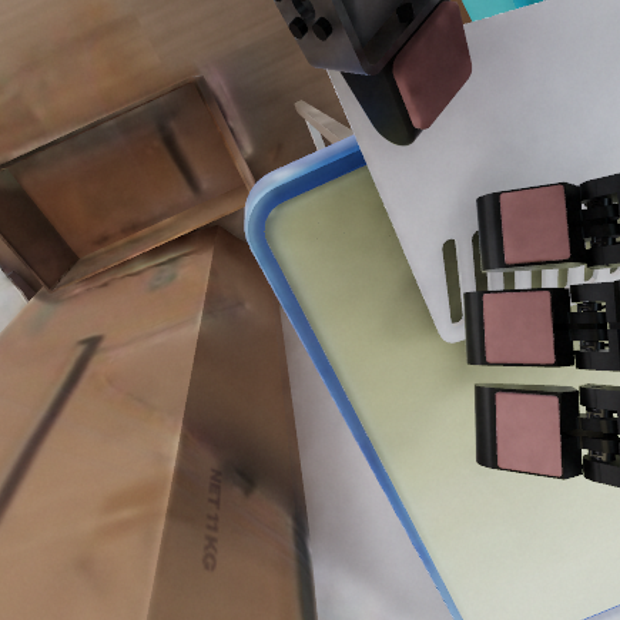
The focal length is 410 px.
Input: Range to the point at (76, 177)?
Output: The camera is 80.9cm from the point at (76, 177).
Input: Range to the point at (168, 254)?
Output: The camera is 82.5cm from the point at (168, 254).
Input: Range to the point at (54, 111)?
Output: The camera is 75.3cm from the point at (54, 111).
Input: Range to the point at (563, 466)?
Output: The camera is 12.4cm from the point at (563, 466).
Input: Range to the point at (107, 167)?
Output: The camera is 80.7cm from the point at (107, 167).
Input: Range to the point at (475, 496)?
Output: The camera is 24.7cm from the point at (475, 496).
